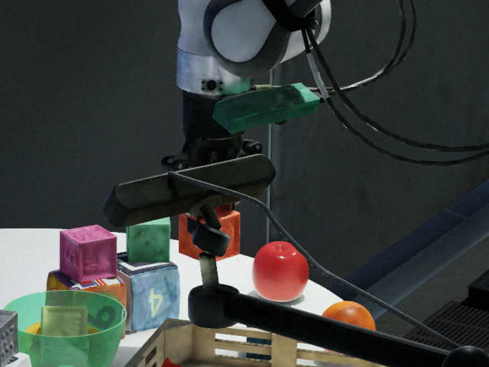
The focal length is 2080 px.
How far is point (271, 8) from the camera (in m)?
2.228
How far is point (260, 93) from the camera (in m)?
2.382
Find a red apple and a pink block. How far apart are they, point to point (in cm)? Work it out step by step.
Red apple: pixel (273, 280), depth ≈ 271.4 cm
Pink block: pixel (94, 259), depth ≈ 257.9 cm
Offset in the image plane ≈ 23.3 cm
Depth offset = 271.4 − 257.9 = 13.5 cm
Straight-line distance = √(offset in the image plane² + depth offset²) = √(23.3² + 13.5²) = 26.9 cm
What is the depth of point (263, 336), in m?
2.499
